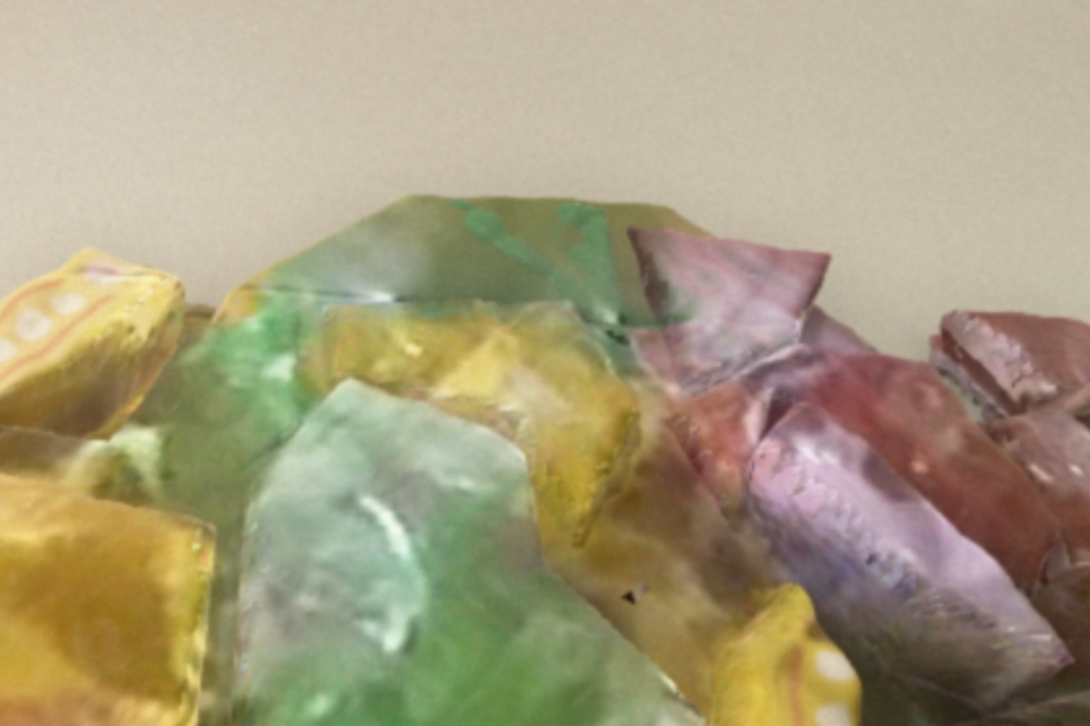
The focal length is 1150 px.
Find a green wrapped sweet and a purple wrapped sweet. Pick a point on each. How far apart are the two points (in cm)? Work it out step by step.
Green wrapped sweet: at (344, 258), depth ≈ 13.1 cm
Purple wrapped sweet: at (888, 537), depth ≈ 10.0 cm
Difference across the image ≈ 5.9 cm
Depth difference = 13.1 - 10.0 = 3.1 cm
Distance = sqrt(difference across the image^2 + depth difference^2) = sqrt(5.9^2 + 3.1^2) = 6.7 cm
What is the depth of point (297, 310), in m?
0.121
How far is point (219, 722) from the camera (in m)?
0.083
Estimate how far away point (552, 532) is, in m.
0.104
